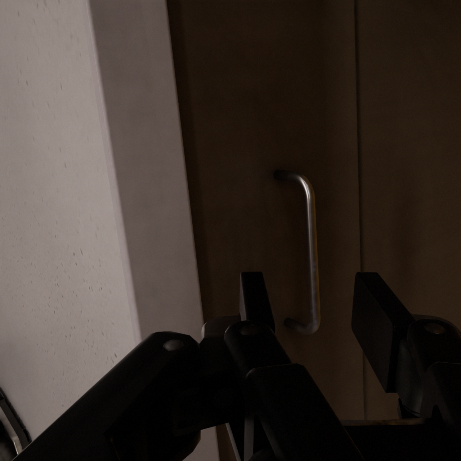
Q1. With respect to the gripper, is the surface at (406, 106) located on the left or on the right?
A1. right

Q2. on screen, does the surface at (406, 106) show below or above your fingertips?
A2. Above

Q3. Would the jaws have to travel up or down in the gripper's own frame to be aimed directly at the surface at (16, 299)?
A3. down

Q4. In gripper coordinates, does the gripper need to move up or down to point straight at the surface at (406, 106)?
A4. up

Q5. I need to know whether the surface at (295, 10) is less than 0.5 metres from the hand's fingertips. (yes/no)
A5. Yes

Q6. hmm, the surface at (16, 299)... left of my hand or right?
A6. left

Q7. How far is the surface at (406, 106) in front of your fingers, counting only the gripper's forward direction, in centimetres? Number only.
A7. 23.7

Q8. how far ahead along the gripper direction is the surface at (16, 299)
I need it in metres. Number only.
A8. 0.249

